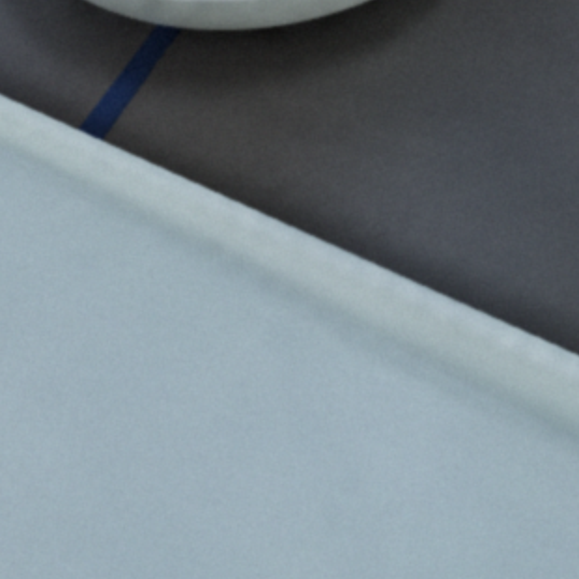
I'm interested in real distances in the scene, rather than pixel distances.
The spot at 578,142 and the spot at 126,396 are 5.4 inches apart.
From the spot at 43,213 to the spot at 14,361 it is 1.6 inches.
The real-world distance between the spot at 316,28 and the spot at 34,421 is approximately 5.8 inches.
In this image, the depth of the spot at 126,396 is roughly 4.4 inches.
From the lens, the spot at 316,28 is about 6.2 inches away.
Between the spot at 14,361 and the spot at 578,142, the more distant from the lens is the spot at 578,142.
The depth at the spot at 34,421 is 4.2 inches.
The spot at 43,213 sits 4.8 inches from the camera.
